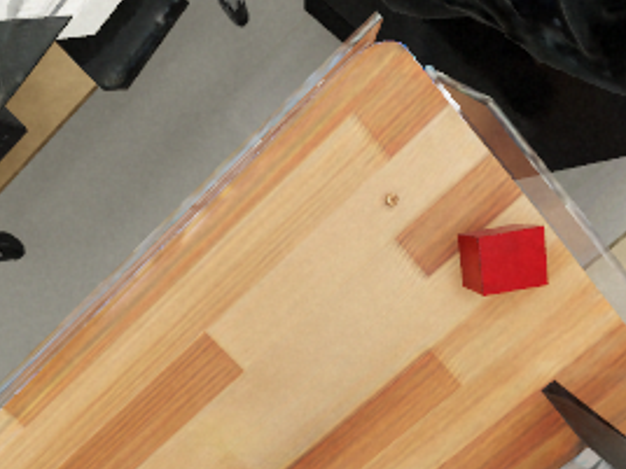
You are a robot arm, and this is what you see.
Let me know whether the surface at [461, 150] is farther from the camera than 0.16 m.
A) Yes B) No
A
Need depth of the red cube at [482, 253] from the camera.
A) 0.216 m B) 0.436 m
A
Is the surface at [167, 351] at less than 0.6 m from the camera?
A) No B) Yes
B
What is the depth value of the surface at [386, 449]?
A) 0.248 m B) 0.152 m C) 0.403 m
A
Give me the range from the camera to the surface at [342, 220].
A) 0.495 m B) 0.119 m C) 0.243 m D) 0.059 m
C
